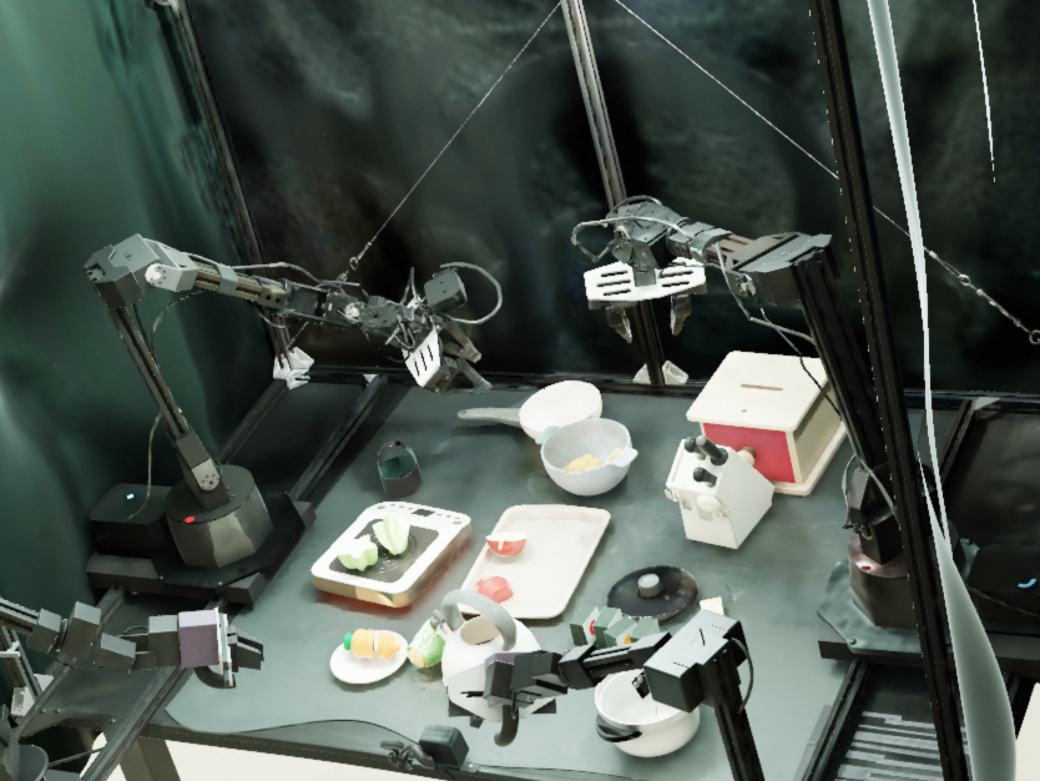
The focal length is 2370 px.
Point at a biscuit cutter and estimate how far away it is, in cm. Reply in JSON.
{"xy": [404, 465], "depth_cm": 324.7}
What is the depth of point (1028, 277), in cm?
293.6
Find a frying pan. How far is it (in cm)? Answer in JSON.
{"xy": [555, 409], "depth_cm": 329.1}
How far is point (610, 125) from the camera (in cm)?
305.8
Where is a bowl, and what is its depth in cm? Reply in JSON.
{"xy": [584, 436], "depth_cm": 316.8}
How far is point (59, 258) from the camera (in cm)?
314.0
